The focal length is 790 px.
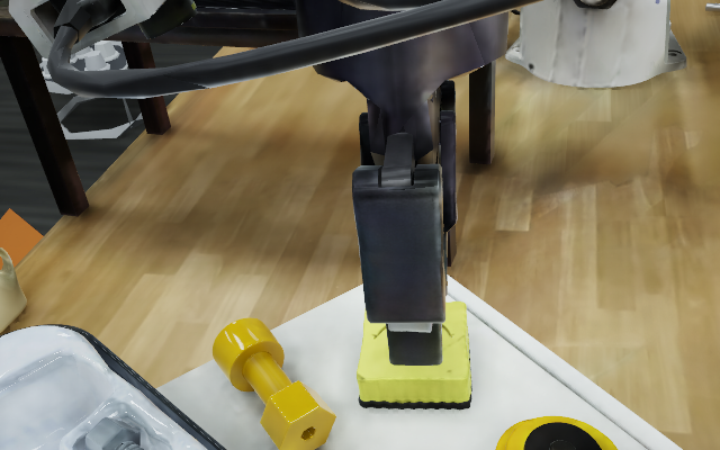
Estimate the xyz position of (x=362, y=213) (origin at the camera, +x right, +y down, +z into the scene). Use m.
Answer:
(0.001, -0.004, 0.245)

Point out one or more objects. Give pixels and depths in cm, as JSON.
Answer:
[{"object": "yellow toy bolt", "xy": [246, 363], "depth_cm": 36.3}, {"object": "dark brown stand", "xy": [71, 201], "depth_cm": 72.8}]

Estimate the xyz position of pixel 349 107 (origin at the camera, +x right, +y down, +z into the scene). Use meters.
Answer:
(-0.012, -0.129, 0.872)

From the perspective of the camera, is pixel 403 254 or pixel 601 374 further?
pixel 601 374

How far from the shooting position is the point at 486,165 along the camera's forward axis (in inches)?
29.24

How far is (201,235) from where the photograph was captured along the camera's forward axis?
27.29 inches

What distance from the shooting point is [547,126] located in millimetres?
793

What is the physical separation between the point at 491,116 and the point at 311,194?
178 millimetres

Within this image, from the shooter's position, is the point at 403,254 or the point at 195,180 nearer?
the point at 403,254

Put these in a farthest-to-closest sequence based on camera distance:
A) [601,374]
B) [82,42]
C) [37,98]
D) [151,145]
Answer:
[151,145]
[37,98]
[601,374]
[82,42]

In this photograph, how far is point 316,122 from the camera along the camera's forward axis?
0.851 metres

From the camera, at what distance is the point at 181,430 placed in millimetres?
289

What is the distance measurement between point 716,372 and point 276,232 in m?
0.361

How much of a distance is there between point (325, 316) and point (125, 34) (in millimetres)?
296

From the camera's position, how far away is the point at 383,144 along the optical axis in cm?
26.4

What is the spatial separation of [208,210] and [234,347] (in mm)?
378

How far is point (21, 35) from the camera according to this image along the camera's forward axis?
2.032 ft

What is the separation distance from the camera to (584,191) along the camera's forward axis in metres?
0.691
